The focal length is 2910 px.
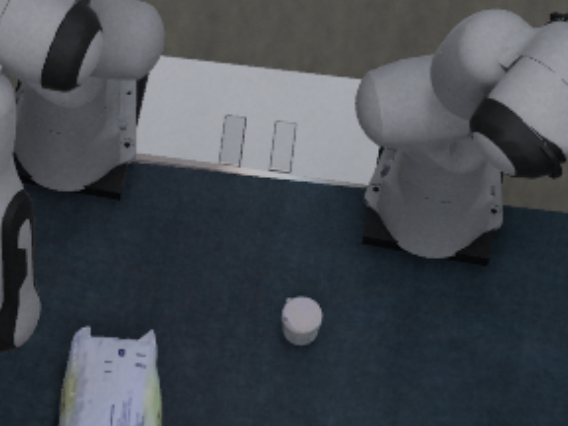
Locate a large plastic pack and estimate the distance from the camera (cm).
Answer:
(117,409), 367.5 cm

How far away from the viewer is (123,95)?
12.957 ft

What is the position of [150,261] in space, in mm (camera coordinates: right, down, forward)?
(-177, 64, 3875)

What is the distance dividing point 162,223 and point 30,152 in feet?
0.661

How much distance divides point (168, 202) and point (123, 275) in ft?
0.405

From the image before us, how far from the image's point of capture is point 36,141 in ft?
12.542

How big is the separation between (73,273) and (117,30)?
0.445m

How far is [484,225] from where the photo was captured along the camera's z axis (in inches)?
152.27

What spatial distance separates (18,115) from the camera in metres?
3.839

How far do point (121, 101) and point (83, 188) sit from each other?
0.449 ft

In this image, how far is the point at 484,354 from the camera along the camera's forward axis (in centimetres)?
384.0

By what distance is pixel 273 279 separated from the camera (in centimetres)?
387.2

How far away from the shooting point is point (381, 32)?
4.886m

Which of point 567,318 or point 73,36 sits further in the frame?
point 567,318

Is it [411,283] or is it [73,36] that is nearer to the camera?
[73,36]

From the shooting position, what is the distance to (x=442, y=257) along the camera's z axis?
3.872m

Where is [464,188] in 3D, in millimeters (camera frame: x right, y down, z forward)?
(231, -32, 3727)
